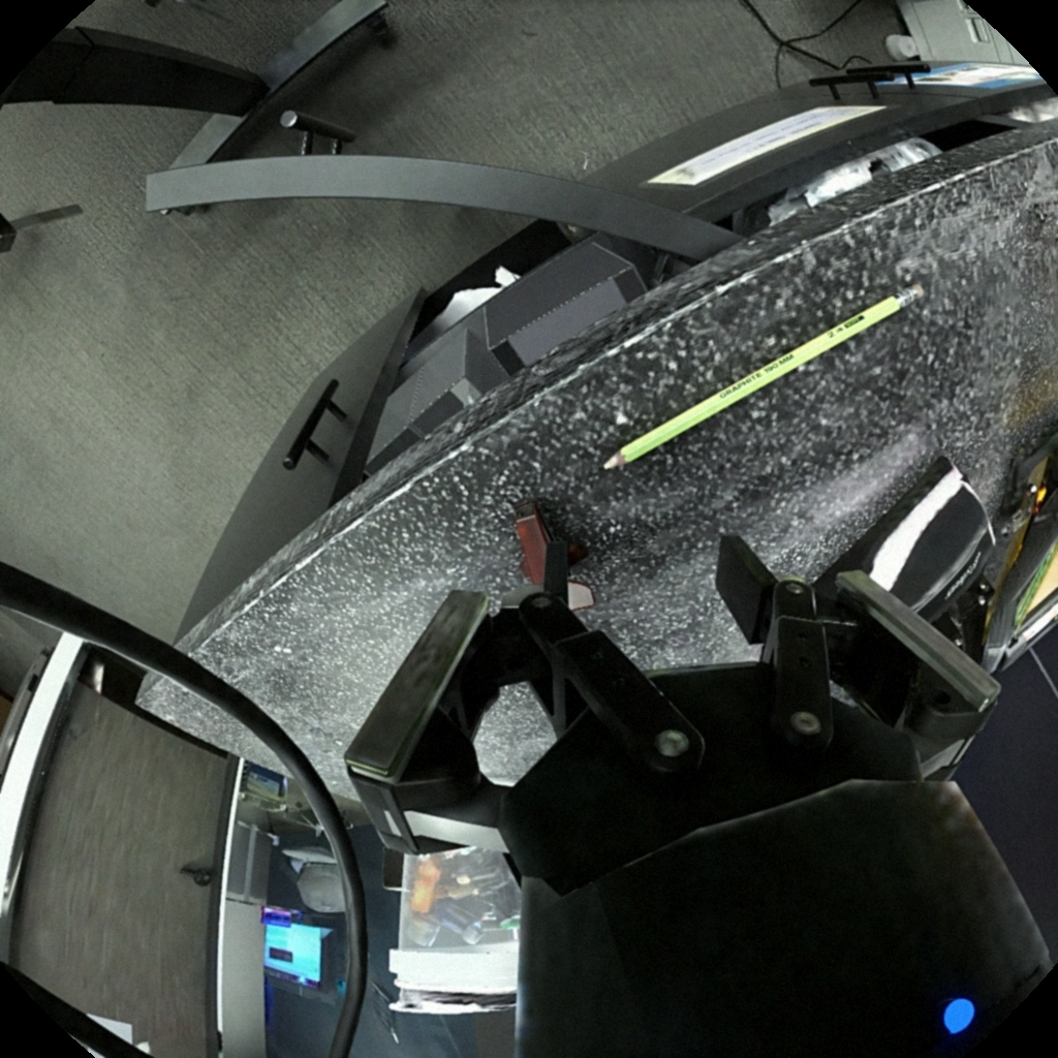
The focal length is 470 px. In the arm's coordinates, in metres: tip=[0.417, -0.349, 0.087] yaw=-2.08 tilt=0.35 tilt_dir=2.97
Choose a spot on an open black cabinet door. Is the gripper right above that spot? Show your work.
Open black cabinet door: pixel (665, 223)
Going straight down, the gripper lands at: (606, 467)
Offset right in the picture ≈ 0.036 m
Offset up in the picture ≈ 0.105 m
Picture right, in the arm's axes = (cos(yaw), sin(yaw)) = (cos(-2.08), sin(-2.08)) = (-0.487, -0.873)
Picture up, in the arm's axes = (-sin(yaw), cos(yaw)) = (0.873, -0.487)
Move = offset right × picture right + offset up × picture up = 0.036 × (-0.487, -0.873) + 0.105 × (0.873, -0.487) = (0.074, -0.083) m
Target = tip + move = (0.417, -0.349) + (0.074, -0.083) = (0.491, -0.432) m
Length of the move = √(0.074² + (-0.083)²) = 0.111 m
Lined up (within 0.02 m)? 0.111 ≥ 0.02, so no
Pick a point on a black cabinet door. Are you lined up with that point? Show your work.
Black cabinet door: pixel (716, 174)
Going straight down, the gripper lands at: (606, 467)
Offset right in the picture ≈ 0.163 m
Offset up in the picture ≈ 0.137 m
Picture right, in the arm's axes = (cos(yaw), sin(yaw)) = (cos(-2.08), sin(-2.08)) = (-0.487, -0.873)
Picture up, in the arm's axes = (-sin(yaw), cos(yaw)) = (0.873, -0.487)
Move = offset right × picture right + offset up × picture up = 0.163 × (-0.487, -0.873) + 0.137 × (0.873, -0.487) = (0.040, -0.209) m
Target = tip + move = (0.417, -0.349) + (0.040, -0.209) = (0.457, -0.558) m
Length of the move = √(0.040² + (-0.209)²) = 0.213 m
Lined up (within 0.02 m)? 0.213 ≥ 0.02, so no
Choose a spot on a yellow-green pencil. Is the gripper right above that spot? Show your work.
Yellow-green pencil: pixel (830, 342)
Going straight down, the gripper lands at: (606, 467)
Offset right in the picture ≈ 0.102 m
Offset up in the picture ≈ 0.064 m
Picture right, in the arm's axes = (cos(yaw), sin(yaw)) = (cos(-2.08), sin(-2.08)) = (-0.487, -0.873)
Picture up, in the arm's axes = (-sin(yaw), cos(yaw)) = (0.873, -0.487)
Move = offset right × picture right + offset up × picture up = 0.102 × (-0.487, -0.873) + 0.064 × (0.873, -0.487) = (0.006, -0.120) m
Target = tip + move = (0.417, -0.349) + (0.006, -0.120) = (0.423, -0.469) m
Length of the move = √(0.006² + (-0.120)²) = 0.120 m
Lined up (within 0.02 m)? 0.120 ≥ 0.02, so no
